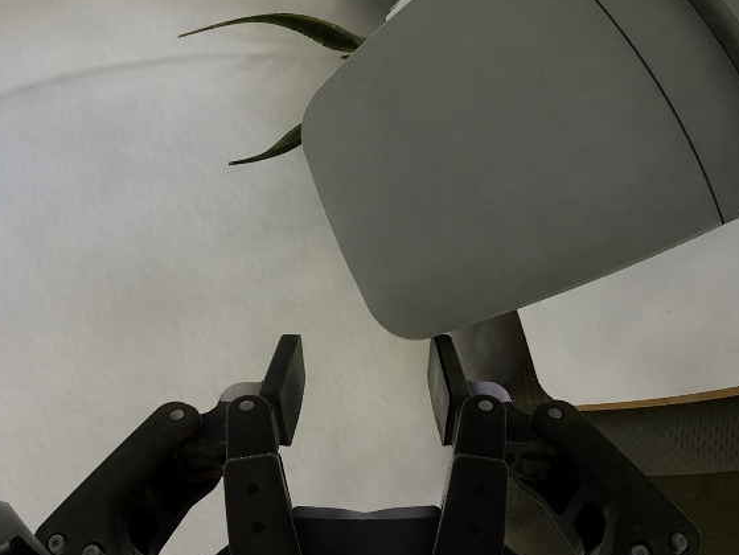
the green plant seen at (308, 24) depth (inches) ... 5.1
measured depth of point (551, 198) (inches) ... 3.4
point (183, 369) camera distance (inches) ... 14.4
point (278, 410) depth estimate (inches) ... 3.7
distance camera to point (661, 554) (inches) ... 1.4
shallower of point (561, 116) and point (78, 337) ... point (561, 116)
